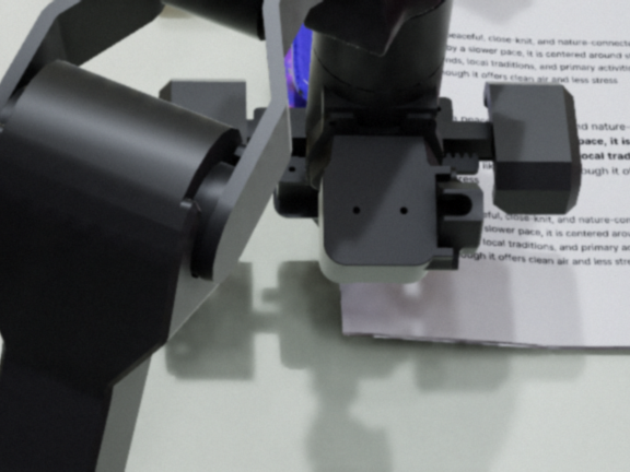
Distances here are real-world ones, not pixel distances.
(1) Distance from the spot at pixel [598, 128] to the spot at pixel [304, 161]?
Solution: approx 8.5 inches
(2) Nearer to camera: the spot at pixel [304, 161], or the spot at pixel [74, 426]?
Solution: The nearer one is the spot at pixel [74, 426].
(3) Checking: how far is the spot at pixel [179, 92] from my camera right now?
Solution: It's about 41.2 inches away.
(4) For this image, determine the depth of the spot at pixel [97, 372].
Solution: Approximately 28.6 inches.
